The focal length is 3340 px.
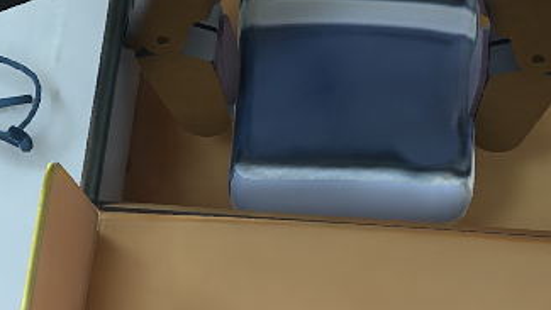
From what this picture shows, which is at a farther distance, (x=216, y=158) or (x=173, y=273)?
(x=216, y=158)

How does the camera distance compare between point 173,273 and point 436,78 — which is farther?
point 436,78

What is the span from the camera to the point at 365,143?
128.9 cm

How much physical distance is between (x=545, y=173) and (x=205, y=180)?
13.6 cm

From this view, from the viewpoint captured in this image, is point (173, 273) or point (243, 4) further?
point (243, 4)

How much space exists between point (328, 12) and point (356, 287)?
0.566 feet

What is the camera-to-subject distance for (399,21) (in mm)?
1341

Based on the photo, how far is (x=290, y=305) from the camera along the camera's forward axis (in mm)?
1203

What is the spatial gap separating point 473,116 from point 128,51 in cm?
13.8

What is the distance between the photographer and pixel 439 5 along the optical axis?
1.349m

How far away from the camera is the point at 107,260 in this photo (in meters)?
1.218

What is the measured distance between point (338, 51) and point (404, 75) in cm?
2.9

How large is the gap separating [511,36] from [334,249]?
11.4cm

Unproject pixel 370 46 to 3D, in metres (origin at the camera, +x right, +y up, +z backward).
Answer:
(0.038, 0.043, -1.330)

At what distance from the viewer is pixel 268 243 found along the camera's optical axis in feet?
4.008

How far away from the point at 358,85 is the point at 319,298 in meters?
0.136

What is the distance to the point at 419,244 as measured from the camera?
1.221 m

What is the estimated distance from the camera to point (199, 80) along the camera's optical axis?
1.299 metres

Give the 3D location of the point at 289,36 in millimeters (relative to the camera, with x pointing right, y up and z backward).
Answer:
(5, 47, -1336)

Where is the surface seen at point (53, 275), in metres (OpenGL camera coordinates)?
(-0.076, -0.041, -1.147)

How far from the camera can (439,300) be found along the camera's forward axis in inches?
47.39
